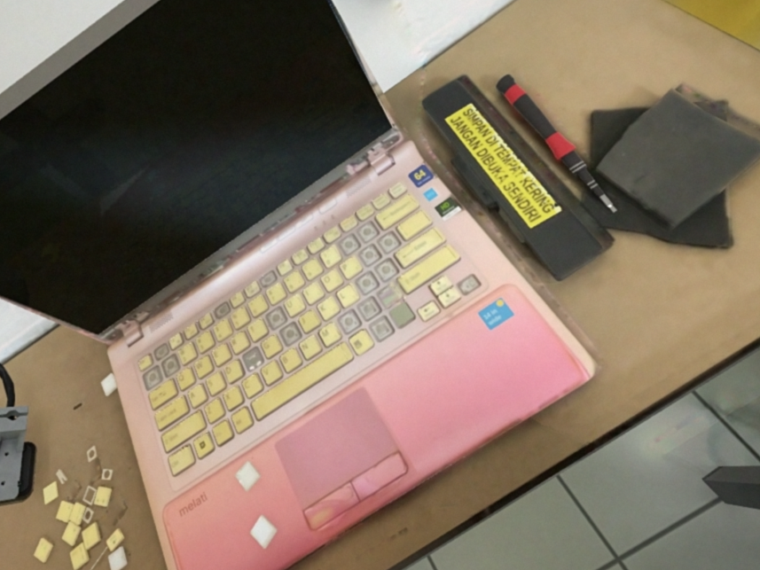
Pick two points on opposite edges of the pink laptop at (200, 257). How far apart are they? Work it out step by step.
Real size ≈ 35.4 cm
Edge pixels: (57, 49), (375, 510)
Size in pixels = √((375 - 57)² + (510 - 49)²) = 560 px
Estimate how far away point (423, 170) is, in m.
0.404
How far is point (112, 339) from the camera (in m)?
0.449
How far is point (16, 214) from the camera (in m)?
0.314
